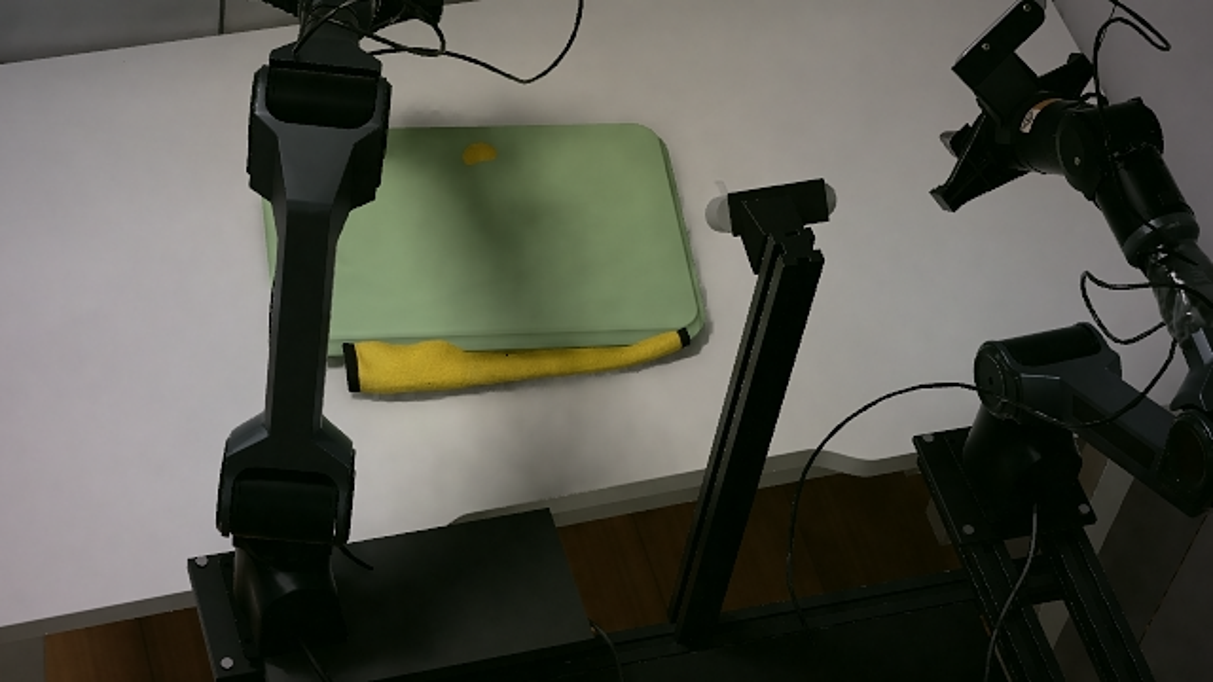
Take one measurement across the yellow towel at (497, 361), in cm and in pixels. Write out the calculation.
Physical span: about 27.6 cm
Opposite edges: (344, 368), (665, 355)
Span in the image = sqrt((665 - 344)^2 + (368 - 355)^2) = 321 px
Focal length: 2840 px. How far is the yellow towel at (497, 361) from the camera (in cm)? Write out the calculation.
Distance = focal length * physical span / span in the image = 2840 * 27.6 / 321 = 244.2 cm
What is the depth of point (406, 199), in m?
2.492
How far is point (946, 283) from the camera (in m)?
2.541
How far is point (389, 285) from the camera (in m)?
2.425
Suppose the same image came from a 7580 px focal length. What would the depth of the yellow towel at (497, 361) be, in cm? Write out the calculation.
Distance = focal length * physical span / span in the image = 7580 * 27.6 / 321 = 651.7 cm
